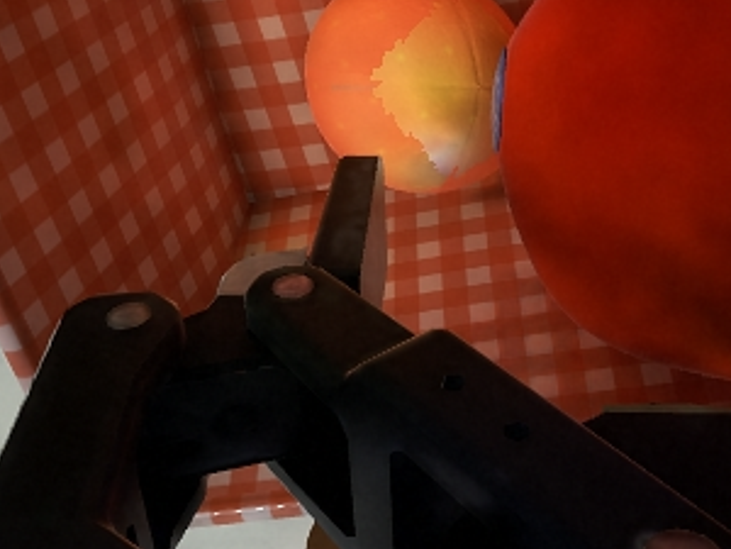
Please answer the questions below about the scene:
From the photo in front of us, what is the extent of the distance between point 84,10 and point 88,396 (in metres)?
0.105

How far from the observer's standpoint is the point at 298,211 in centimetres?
23.8

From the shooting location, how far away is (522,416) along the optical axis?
3.42 inches

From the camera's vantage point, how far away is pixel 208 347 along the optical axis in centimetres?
11.5

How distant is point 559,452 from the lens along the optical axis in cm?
8.3

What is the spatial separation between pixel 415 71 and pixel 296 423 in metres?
0.080

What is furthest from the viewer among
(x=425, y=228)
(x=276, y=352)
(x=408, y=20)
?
(x=425, y=228)

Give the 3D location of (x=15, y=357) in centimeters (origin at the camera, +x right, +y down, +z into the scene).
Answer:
(-5.8, 1.4, 16.6)

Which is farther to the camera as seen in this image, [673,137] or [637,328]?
[637,328]

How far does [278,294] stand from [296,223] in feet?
0.402

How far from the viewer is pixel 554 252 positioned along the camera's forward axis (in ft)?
0.506

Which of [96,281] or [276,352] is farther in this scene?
[96,281]

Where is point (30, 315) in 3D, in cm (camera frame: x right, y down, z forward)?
(-5.6, 0.7, 16.7)

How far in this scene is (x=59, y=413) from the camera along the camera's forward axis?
0.097 meters

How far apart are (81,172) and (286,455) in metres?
0.084

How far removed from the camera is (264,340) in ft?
0.368

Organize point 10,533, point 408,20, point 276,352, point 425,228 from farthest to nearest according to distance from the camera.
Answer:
point 425,228 → point 408,20 → point 276,352 → point 10,533

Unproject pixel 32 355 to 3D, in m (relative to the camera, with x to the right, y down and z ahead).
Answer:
(-0.056, 0.013, 0.168)

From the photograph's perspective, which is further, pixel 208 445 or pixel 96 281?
pixel 96 281

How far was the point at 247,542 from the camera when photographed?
0.323 meters

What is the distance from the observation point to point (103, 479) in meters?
0.089

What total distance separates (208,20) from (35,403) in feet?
0.465

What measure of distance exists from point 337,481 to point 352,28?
95 millimetres
